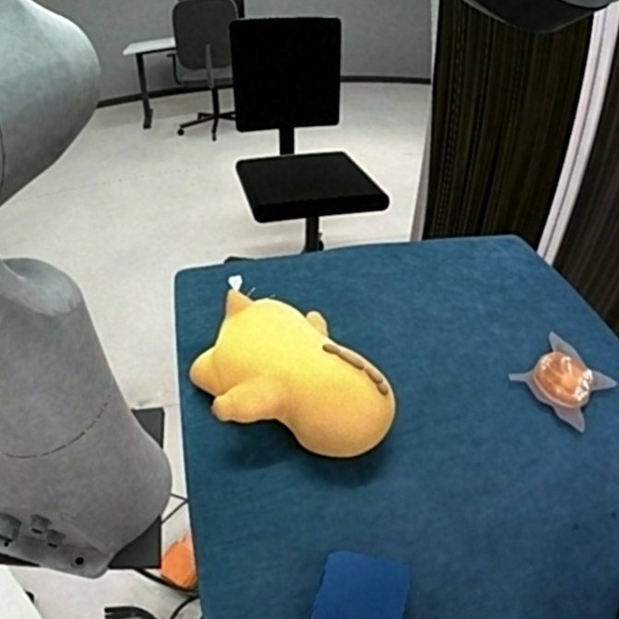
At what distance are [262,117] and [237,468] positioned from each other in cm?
141.8

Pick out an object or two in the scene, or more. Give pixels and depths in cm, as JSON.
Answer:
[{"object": "blue block", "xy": [368, 602], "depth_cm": 25.6}, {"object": "wrapped orange brown bread", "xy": [565, 388], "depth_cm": 44.8}, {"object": "yellow plush toy", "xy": [268, 350], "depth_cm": 38.5}]

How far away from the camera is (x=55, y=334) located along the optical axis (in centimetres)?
21.0

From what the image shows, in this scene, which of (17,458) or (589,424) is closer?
(17,458)

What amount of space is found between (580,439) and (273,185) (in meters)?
1.183

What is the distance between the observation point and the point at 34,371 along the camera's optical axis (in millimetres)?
203

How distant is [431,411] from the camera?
1.485 ft

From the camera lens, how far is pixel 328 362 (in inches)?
14.85

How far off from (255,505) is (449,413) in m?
0.224

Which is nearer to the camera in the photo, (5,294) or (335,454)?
(5,294)

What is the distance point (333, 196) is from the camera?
134.4 centimetres

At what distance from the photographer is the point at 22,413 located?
0.209m

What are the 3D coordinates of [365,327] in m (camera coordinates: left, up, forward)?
(-0.070, -0.021, 0.550)

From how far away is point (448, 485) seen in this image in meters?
0.386

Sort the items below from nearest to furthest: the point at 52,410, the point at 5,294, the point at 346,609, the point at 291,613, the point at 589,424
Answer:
the point at 5,294, the point at 52,410, the point at 346,609, the point at 291,613, the point at 589,424

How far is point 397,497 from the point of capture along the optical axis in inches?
14.81

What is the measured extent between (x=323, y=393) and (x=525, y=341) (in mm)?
329

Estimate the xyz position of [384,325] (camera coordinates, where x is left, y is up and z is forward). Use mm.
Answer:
(-94, -19, 554)
